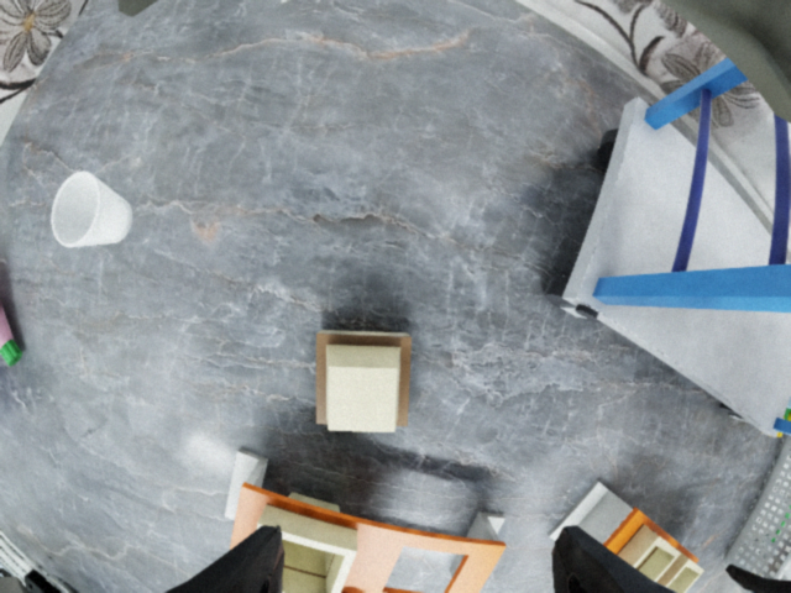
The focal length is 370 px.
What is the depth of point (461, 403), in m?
0.21
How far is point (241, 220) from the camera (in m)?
0.20
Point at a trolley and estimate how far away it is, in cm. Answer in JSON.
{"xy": [650, 262], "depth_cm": 15.9}
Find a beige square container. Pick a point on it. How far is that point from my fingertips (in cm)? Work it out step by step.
Where the fingertips would meet: pixel (421, 558), depth ≈ 8.2 cm
Beige square container: pixel (372, 387), depth ≈ 15.6 cm
Ahead = object depth - fingertip depth = 15.6 - 8.2 = 7.4 cm
Right of the fingertips ≈ -1.7 cm
Down from the fingertips ≈ -3.2 cm
Total distance = √(ahead² + right² + down²) = √(7.4² + (-1.7)² + (-3.2)²) = 8.2 cm
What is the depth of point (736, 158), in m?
0.26
